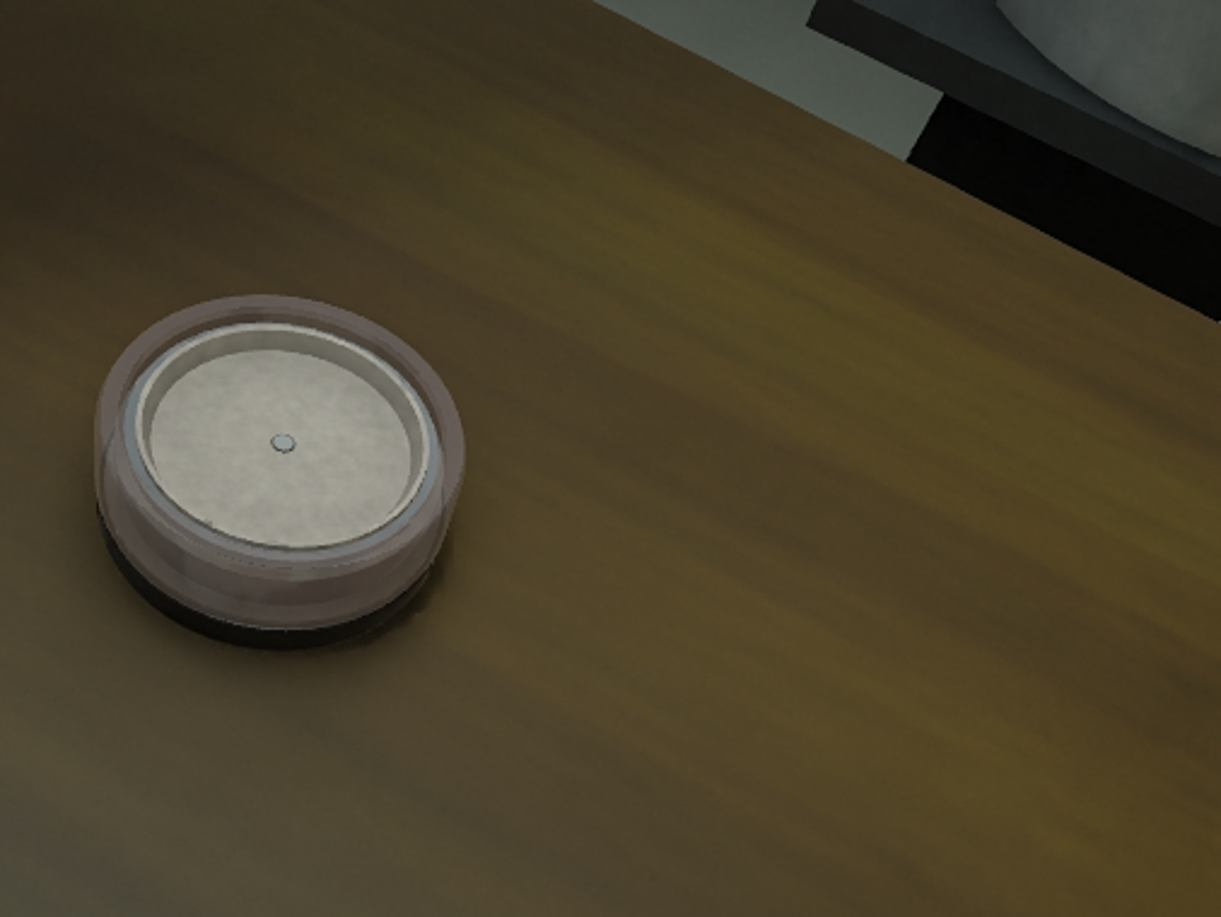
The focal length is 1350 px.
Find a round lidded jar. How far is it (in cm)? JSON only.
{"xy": [220, 433], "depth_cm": 21.6}
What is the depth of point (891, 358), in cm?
29.0
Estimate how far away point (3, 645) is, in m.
0.206
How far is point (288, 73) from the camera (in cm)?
30.5
